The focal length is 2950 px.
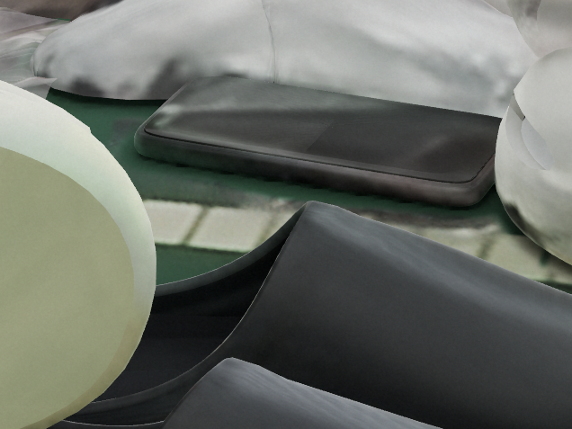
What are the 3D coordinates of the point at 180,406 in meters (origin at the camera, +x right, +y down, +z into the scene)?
(-0.033, 0.061, 0.928)

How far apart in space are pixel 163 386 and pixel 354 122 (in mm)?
308

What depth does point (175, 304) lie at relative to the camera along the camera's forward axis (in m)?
1.121

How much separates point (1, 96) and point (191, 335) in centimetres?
35.4

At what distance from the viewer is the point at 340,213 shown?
3.474 feet

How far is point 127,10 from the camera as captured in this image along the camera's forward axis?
1.389 m

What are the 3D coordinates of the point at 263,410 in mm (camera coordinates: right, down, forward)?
(-7, 62, 932)

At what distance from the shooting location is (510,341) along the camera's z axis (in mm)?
1033

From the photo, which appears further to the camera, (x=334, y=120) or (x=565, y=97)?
(x=334, y=120)

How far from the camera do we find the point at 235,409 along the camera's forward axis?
930 mm

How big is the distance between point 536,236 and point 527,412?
205 millimetres

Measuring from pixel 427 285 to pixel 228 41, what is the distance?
1.183 feet

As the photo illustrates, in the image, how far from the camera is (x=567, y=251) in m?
1.207

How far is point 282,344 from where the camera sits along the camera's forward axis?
3.394 feet

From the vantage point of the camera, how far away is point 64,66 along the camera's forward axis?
4.532 feet

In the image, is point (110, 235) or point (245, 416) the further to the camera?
point (245, 416)

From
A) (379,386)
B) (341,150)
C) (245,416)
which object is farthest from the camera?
(341,150)

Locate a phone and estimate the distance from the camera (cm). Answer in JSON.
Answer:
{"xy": [361, 147], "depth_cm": 130.2}
